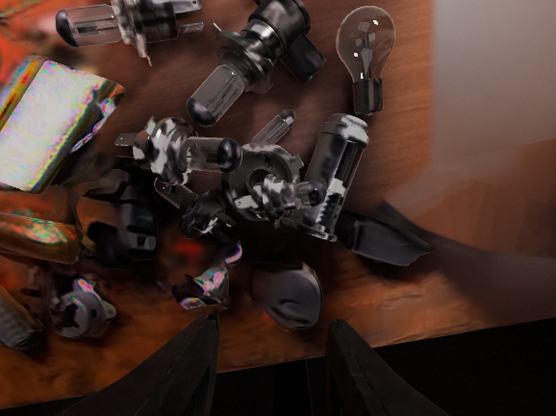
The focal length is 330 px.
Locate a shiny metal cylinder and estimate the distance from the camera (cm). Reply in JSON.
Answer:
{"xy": [329, 166], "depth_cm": 16.2}

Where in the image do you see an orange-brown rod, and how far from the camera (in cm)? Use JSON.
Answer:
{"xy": [8, 232], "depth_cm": 17.4}

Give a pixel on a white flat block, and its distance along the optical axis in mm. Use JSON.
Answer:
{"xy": [71, 95], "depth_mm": 180}

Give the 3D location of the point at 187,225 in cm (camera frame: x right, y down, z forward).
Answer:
(-4.6, 0.9, 16.6)

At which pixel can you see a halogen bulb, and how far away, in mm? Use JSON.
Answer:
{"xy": [137, 29], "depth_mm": 157}

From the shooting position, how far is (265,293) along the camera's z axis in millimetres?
181

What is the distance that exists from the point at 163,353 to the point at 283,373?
577mm

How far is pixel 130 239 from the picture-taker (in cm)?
16.5

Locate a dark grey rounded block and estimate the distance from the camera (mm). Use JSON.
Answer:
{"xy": [280, 292], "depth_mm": 177}

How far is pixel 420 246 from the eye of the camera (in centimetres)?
16.4

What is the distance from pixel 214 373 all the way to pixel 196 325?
1.6cm

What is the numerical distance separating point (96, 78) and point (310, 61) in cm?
11.5

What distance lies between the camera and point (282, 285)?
6.93 inches

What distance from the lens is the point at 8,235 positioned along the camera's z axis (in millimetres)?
173

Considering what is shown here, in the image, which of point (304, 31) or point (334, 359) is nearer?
point (334, 359)

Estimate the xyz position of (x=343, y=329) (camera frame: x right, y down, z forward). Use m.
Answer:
(0.017, 0.032, 0.085)

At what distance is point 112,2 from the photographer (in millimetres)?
158

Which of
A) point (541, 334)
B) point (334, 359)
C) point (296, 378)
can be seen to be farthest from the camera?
point (541, 334)

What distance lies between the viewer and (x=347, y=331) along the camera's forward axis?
8.3 centimetres

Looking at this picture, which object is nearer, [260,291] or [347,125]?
[347,125]

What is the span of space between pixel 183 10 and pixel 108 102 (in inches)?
2.48

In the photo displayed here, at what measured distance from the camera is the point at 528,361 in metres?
0.963
